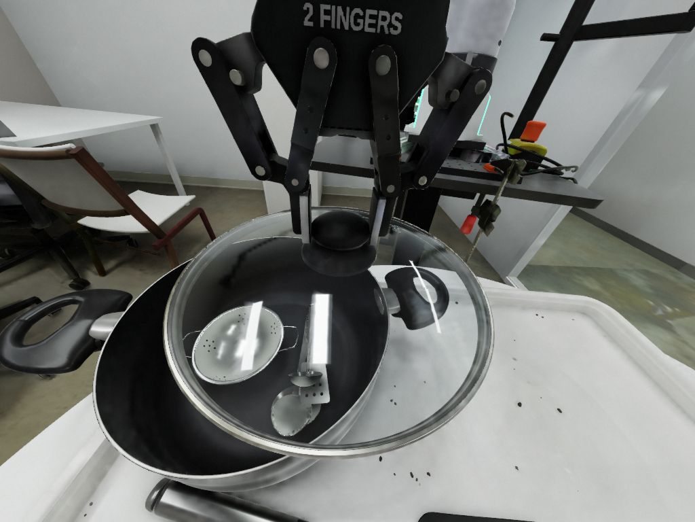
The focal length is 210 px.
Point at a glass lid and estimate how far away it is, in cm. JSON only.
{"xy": [351, 355], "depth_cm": 11.3}
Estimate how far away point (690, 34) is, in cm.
76.9
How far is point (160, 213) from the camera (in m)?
1.193
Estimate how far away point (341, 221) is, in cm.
15.0
